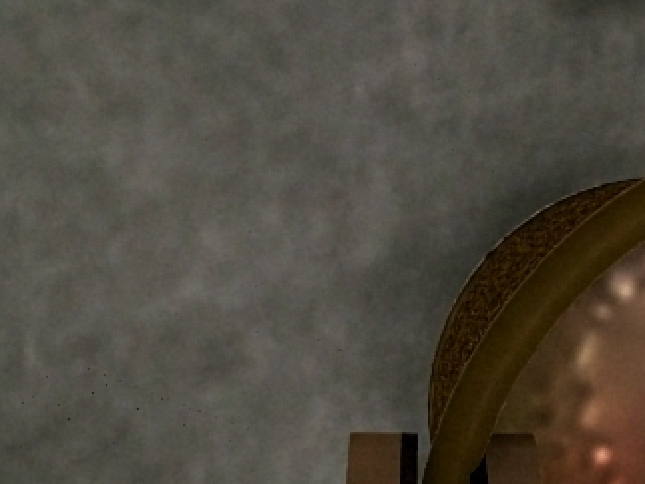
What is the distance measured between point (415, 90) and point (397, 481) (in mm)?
135

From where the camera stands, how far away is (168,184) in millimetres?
233

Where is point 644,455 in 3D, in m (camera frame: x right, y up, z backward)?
(0.057, -0.037, -0.192)

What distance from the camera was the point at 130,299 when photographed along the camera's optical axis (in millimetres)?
236

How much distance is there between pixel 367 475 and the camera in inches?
4.09

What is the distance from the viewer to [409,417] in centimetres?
23.1

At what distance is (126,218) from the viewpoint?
0.235 m

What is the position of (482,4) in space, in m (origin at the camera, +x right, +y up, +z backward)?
(0.032, 0.047, -0.224)

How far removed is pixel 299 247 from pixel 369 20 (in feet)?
0.157

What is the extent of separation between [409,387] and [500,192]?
0.044 meters

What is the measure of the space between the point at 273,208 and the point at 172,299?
2.9 centimetres

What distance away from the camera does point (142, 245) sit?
0.235m

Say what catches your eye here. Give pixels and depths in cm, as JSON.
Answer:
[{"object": "black mesh pen cup", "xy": [564, 333], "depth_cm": 19.3}]

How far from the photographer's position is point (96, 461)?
23.9 cm

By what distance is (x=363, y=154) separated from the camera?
0.228m
